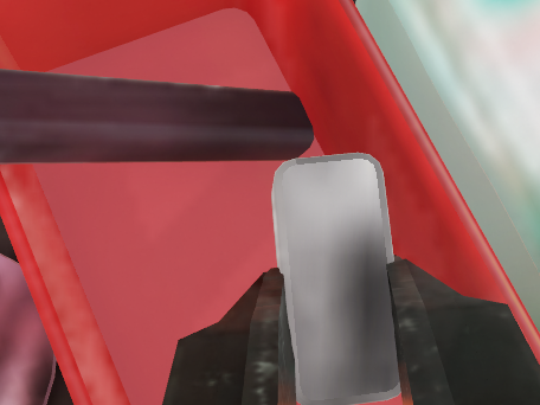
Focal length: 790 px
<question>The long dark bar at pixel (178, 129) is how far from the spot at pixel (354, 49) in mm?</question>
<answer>Approximately 44 mm.</answer>
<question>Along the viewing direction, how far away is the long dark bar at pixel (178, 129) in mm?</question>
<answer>Approximately 178 mm.</answer>
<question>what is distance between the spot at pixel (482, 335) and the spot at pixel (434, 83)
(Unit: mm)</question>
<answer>Approximately 97 mm.</answer>
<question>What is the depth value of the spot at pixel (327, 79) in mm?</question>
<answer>Approximately 198 mm.</answer>
